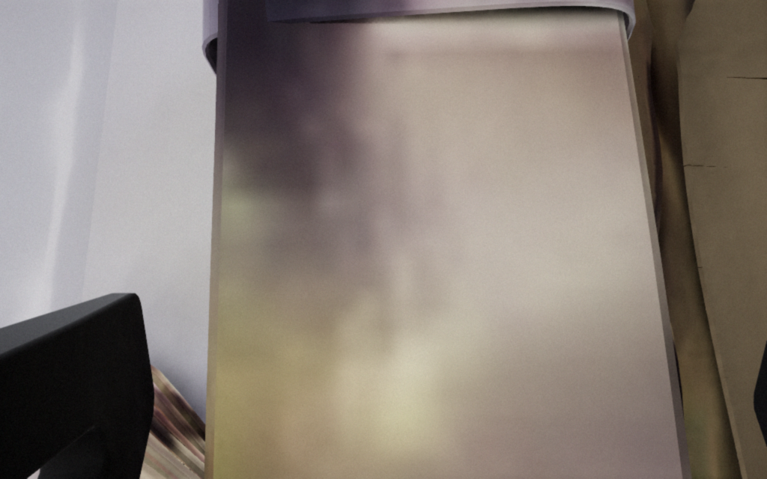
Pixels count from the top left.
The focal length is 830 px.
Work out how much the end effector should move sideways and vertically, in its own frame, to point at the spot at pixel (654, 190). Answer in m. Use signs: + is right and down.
[0.082, 0.058]
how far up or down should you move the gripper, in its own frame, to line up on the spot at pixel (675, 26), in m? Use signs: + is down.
0.016
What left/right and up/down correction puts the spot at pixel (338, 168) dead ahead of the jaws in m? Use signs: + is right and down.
[-0.012, -0.018]
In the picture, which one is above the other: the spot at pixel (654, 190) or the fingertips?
the spot at pixel (654, 190)
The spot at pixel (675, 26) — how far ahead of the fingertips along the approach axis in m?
0.233
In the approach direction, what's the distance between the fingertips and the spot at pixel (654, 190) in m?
0.180
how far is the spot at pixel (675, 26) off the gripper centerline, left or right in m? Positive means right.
0.099
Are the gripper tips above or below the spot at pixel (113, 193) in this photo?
below
